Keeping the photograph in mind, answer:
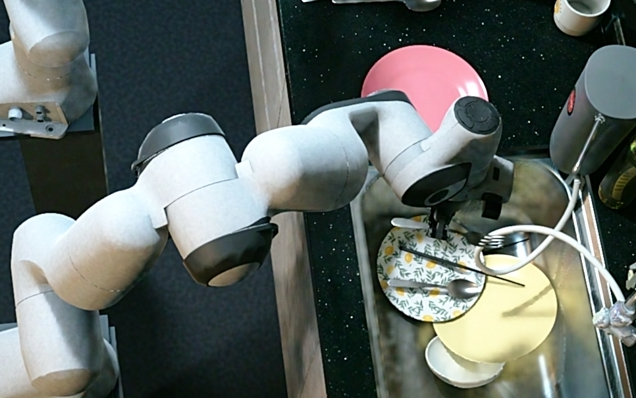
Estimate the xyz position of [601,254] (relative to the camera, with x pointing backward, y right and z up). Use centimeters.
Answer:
(-243.5, 48.9, -9.6)

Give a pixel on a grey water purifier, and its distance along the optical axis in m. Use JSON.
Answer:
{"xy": [593, 105], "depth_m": 2.233}

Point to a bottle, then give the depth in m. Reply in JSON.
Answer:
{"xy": [633, 170], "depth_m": 2.301}

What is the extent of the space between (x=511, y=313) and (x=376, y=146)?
2.273 feet

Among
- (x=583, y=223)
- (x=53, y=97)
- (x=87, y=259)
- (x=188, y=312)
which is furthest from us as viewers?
(x=188, y=312)

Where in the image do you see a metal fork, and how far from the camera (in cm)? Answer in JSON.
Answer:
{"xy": [474, 240], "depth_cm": 226.9}

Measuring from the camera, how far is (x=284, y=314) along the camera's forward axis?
9.810 feet

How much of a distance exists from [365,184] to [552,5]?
50.0 centimetres

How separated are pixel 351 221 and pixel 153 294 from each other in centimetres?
92.7

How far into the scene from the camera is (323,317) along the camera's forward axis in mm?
2321

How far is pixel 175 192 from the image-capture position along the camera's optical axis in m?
1.690

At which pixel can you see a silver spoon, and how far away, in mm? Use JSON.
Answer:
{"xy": [417, 1], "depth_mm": 2568}

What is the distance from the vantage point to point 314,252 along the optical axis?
236.4 centimetres

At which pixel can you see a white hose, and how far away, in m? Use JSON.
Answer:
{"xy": [551, 233], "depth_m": 2.319}

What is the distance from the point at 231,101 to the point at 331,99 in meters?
0.953

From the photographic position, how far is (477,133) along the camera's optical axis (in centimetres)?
195.3

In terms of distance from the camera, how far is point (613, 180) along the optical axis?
2.369 meters

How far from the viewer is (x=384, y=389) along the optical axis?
2.317m

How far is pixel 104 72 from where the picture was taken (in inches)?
133.71

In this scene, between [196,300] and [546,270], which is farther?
[196,300]

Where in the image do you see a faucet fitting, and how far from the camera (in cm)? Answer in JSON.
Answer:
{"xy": [623, 317], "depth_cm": 208.4}

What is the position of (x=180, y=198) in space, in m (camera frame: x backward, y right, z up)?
(-1.686, -0.164, 0.001)

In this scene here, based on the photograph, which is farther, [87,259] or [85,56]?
[85,56]
